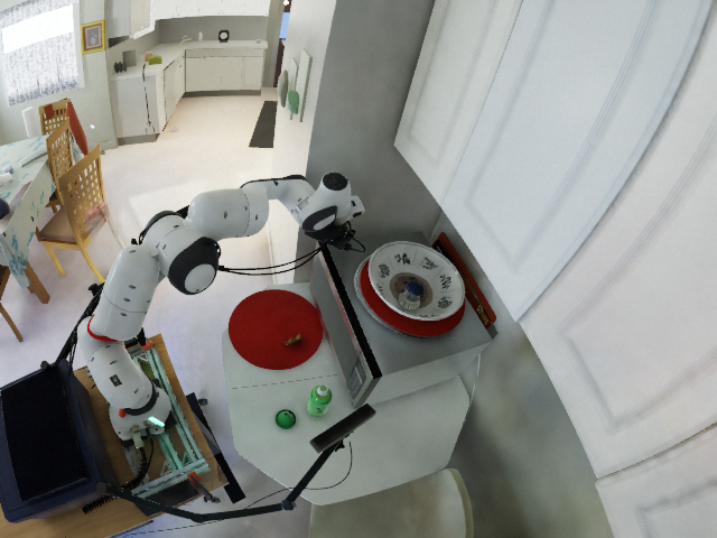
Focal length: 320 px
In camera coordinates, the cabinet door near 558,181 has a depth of 0.433 metres.
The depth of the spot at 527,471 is 0.856 metres.
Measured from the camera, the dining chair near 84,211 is 1.545 metres away.
